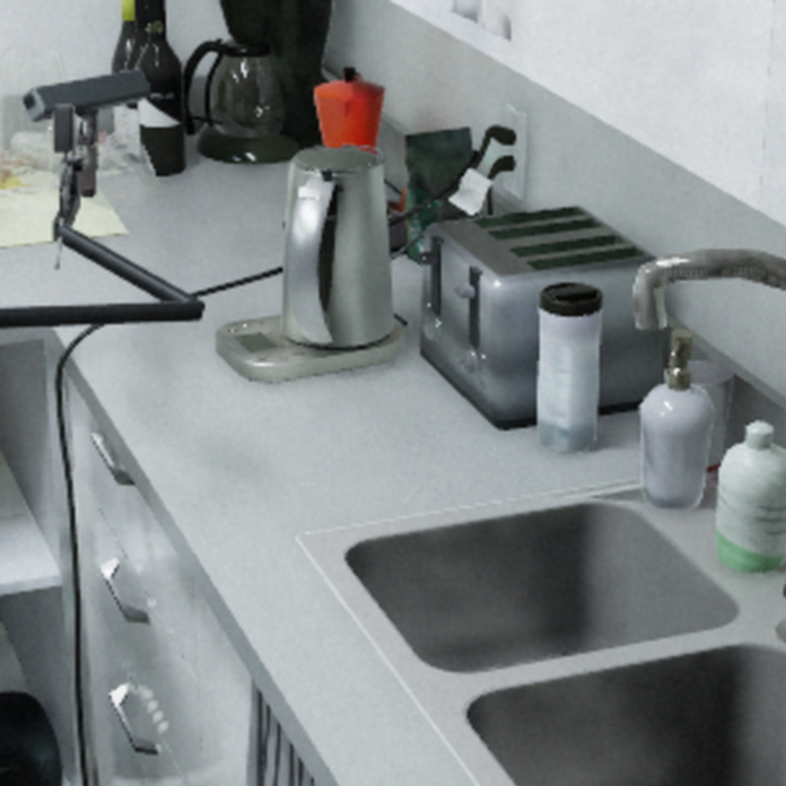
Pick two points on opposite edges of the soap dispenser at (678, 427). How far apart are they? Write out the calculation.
Real size ≈ 19.8 cm
Opposite edges: (678, 330), (678, 511)
Apparent size = 511 - 330 = 181 px
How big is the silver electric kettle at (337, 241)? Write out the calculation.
Real size ≈ 25.0 cm
Opposite edges: (337, 148), (337, 350)
Apparent size = 350 - 148 = 202 px
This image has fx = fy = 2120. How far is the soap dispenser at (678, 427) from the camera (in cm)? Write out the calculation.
Depth = focal length * real size / apparent size = 2120 * 19.8 / 181 = 231.9 cm
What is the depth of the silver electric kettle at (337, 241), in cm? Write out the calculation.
Depth = focal length * real size / apparent size = 2120 * 25.0 / 202 = 262.4 cm
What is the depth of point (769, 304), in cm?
229.9
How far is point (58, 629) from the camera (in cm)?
318.2
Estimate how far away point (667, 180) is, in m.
2.48
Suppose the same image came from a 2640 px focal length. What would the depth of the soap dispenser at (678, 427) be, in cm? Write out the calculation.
Depth = focal length * real size / apparent size = 2640 * 19.8 / 181 = 288.8 cm
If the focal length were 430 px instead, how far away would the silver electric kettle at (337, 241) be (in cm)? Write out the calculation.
Depth = focal length * real size / apparent size = 430 * 25.0 / 202 = 53.2 cm
